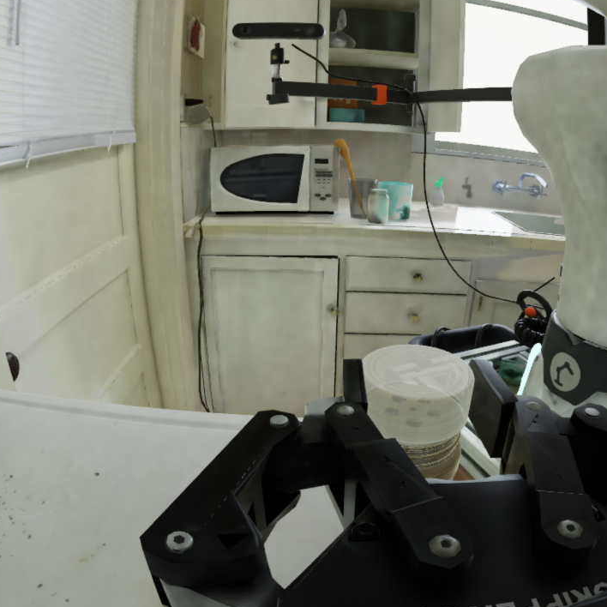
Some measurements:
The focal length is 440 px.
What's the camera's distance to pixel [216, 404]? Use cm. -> 174 centimeters
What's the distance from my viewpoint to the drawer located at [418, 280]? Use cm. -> 147 centimeters
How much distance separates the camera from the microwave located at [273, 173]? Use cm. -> 155 centimeters
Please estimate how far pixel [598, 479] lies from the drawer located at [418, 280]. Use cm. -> 140 centimeters
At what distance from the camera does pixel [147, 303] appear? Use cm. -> 146 centimeters
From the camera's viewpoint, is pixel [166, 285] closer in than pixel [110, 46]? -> no
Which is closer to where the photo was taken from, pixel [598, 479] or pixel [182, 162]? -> pixel [598, 479]
